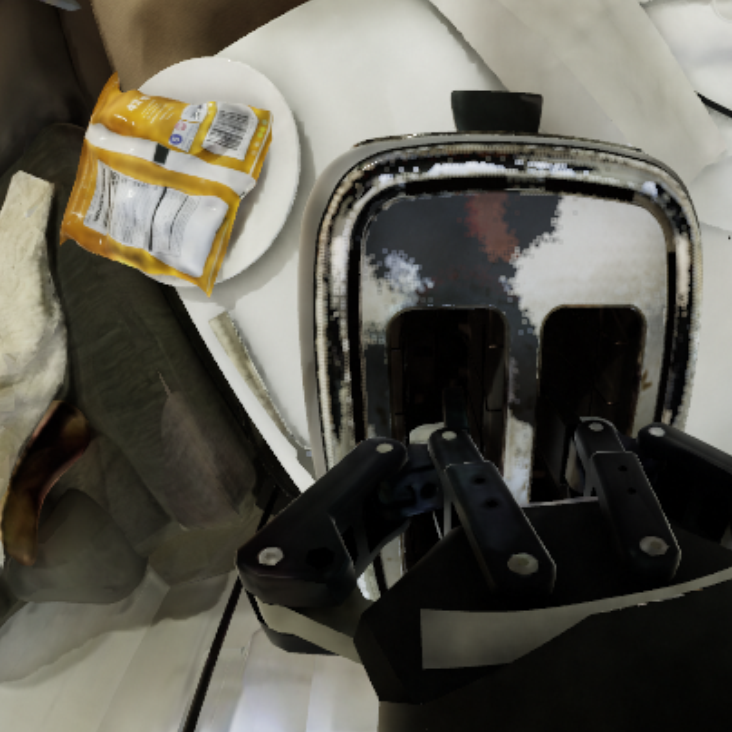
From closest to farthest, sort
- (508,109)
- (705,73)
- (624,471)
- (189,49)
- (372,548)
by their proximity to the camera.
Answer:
1. (624,471)
2. (372,548)
3. (508,109)
4. (705,73)
5. (189,49)

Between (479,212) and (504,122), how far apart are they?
0.062 m

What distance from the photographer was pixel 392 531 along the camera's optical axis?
0.118m

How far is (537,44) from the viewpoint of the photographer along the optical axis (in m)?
0.205

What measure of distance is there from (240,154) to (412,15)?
15.8cm

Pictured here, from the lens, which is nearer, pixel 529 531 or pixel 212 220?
pixel 529 531

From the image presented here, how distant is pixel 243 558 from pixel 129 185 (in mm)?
283

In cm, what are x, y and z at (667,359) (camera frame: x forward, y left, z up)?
(12.9, -10.5, 0.2)

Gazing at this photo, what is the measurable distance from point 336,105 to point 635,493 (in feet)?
0.975

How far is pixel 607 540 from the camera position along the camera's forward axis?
0.075 meters

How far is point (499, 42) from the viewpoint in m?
0.217

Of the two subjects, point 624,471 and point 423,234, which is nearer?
point 624,471

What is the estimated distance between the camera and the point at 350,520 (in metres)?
0.099

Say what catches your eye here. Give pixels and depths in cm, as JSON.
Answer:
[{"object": "orange snack bag", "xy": [160, 212], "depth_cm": 27.1}, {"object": "white paper sheet", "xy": [609, 48], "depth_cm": 21.0}, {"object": "white plate", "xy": [250, 241], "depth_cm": 29.9}]

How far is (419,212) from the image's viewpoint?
0.123 m

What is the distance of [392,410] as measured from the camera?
5.71 inches

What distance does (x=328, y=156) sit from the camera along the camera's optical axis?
28.7 centimetres

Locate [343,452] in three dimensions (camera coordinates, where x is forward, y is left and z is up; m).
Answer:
(0.149, 0.008, -0.029)
